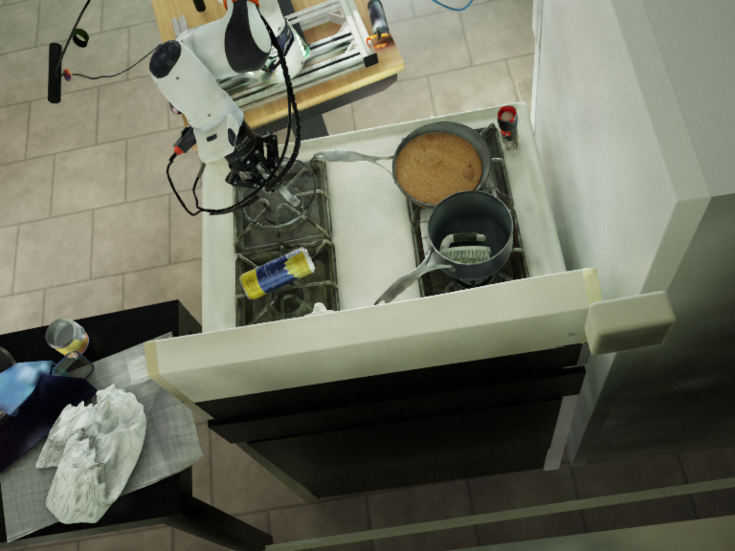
[request] The crumpled white cloth at (x=82, y=432): less than 2 meters from camera? Return a boolean.
[reply] true
[request] The point at (x=191, y=175) — depth, in metres?
[reply] 2.90
[request] From this vantage point, how far off is the grate at (x=322, y=282), in metres?
[reply] 1.55
